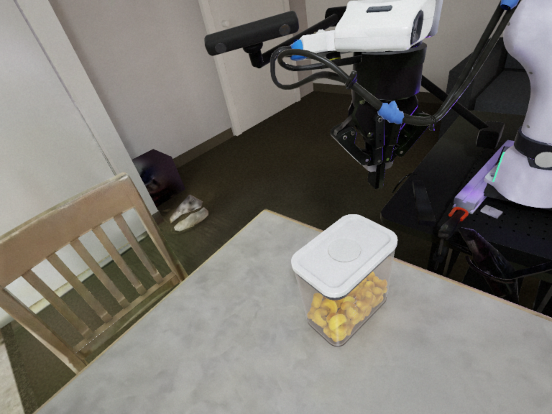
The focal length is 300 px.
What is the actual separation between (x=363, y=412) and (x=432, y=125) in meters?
0.41

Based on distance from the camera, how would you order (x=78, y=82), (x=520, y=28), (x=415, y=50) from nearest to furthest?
(x=415, y=50) → (x=520, y=28) → (x=78, y=82)

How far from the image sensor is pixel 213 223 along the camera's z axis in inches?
82.26

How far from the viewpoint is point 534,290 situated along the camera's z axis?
4.346 feet

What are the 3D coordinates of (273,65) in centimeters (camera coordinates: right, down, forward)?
(-0.3, -17.0, 36.5)

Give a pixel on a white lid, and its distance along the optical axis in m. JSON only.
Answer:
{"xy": [349, 237], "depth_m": 0.498}

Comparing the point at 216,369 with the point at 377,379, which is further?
the point at 216,369

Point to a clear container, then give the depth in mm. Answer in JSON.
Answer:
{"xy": [325, 318], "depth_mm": 473}

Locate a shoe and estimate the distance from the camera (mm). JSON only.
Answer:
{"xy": [189, 222], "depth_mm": 2062}

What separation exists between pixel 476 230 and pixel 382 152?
1.427 feet

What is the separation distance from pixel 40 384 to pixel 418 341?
65.75 inches

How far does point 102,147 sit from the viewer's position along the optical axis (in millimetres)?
1759

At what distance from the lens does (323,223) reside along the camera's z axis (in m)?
1.90

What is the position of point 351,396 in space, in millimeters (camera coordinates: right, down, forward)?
(114, 286, 458)

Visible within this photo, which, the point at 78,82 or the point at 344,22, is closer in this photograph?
the point at 344,22

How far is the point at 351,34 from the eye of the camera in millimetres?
257

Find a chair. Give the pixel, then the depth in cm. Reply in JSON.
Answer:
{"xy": [97, 207], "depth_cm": 85.6}

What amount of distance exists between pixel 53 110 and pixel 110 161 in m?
0.38

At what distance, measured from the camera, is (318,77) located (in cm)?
29.1

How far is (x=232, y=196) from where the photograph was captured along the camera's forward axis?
2.31 meters

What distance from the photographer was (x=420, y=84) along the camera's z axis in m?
0.33
